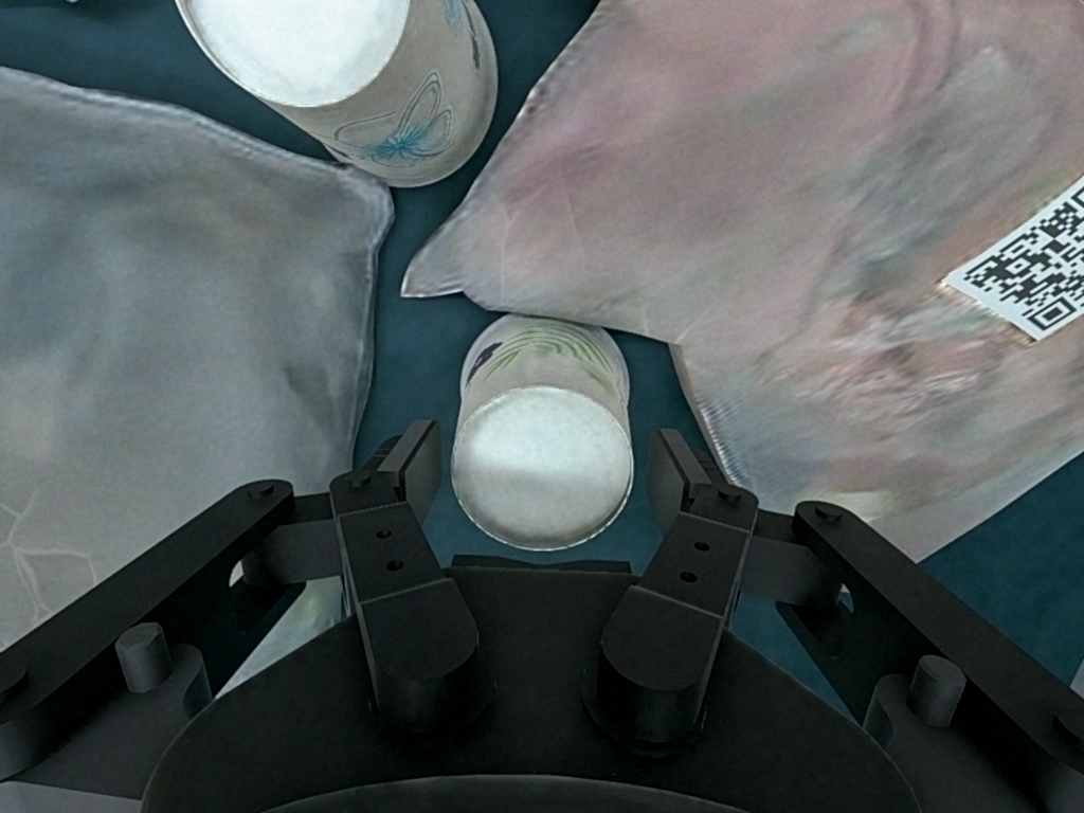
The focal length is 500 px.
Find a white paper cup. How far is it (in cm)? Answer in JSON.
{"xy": [547, 393], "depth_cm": 14.0}
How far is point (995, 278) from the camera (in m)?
0.154
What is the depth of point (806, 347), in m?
0.179
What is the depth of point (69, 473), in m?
0.188
